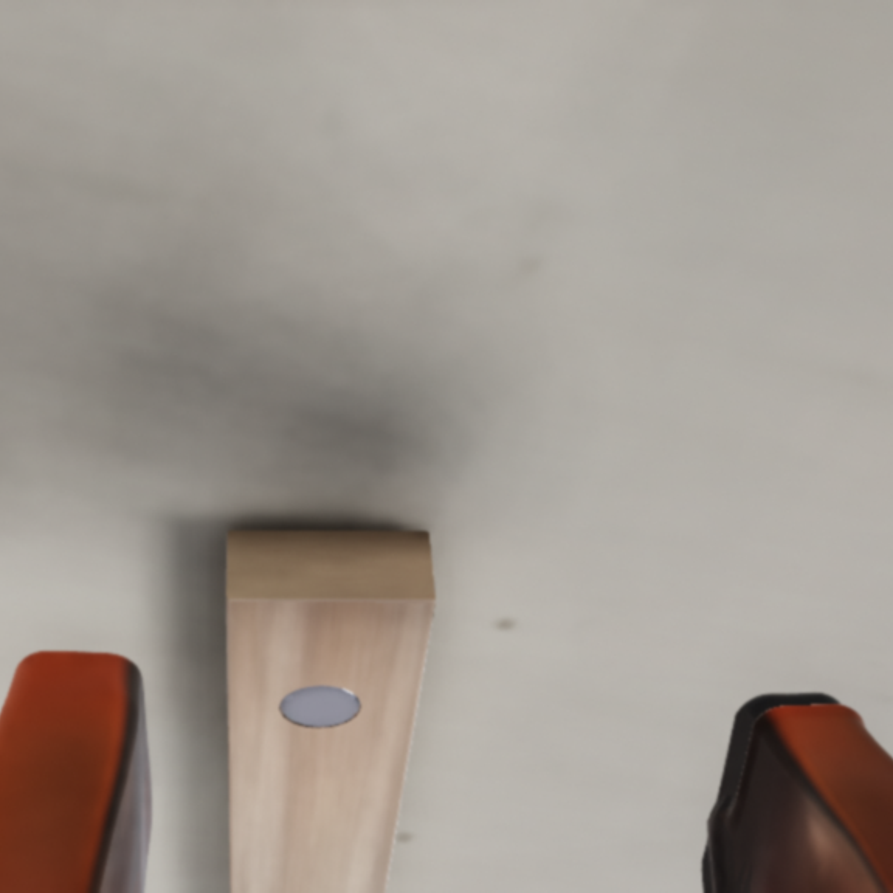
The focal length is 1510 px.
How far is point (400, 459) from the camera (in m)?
0.124
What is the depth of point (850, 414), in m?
0.120
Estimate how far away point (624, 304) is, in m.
0.111
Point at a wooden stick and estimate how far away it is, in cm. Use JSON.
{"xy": [340, 628], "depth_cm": 13.0}
